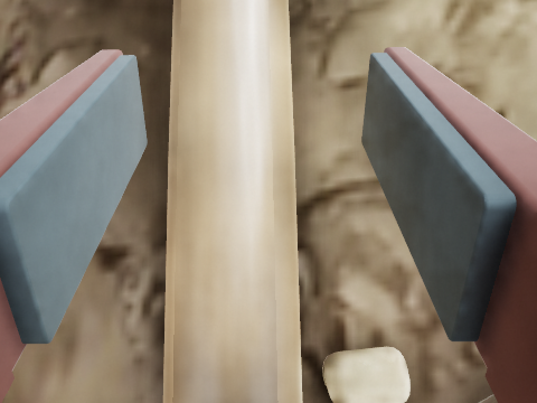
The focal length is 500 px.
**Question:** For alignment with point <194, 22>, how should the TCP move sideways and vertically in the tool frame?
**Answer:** Correction is 1.3 centimeters to the left and 1.4 centimeters up.

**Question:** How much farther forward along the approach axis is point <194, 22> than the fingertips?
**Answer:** Around 0.9 centimeters to go.

